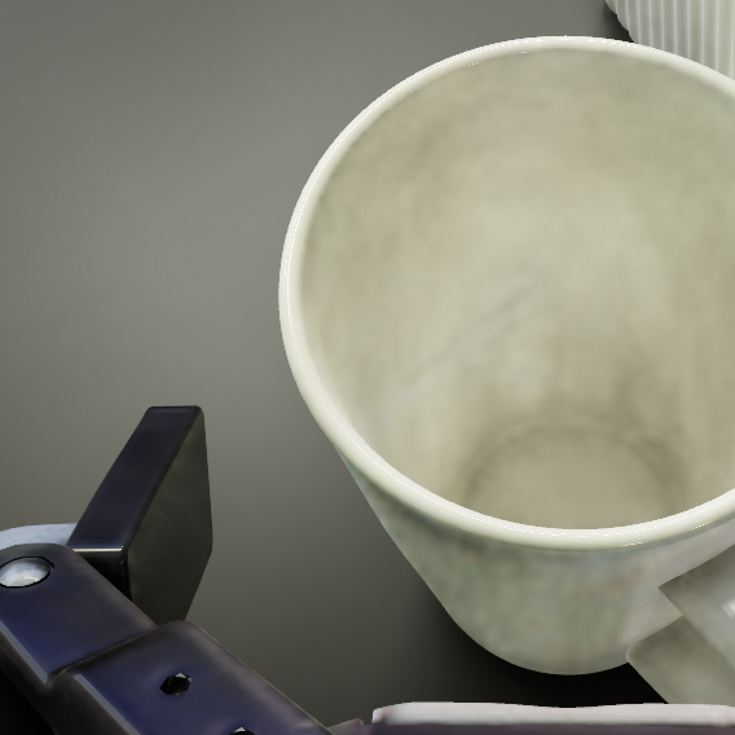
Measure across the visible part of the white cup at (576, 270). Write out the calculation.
True size ~ 11.2 cm
Edge pixels: (575, 673), (577, 36)
Apparent size = sqrt((577 - 575)**2 + (673 - 36)**2) = 637 px
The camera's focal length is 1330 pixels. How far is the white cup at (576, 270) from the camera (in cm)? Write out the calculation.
Distance = focal length * true size / apparent size = 1330 * 11.2 / 637 = 23.4 cm
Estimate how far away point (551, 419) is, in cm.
28.5
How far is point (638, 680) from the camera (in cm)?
26.5
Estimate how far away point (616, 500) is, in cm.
27.8
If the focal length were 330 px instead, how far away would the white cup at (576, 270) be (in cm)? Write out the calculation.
Distance = focal length * true size / apparent size = 330 * 11.2 / 637 = 5.8 cm
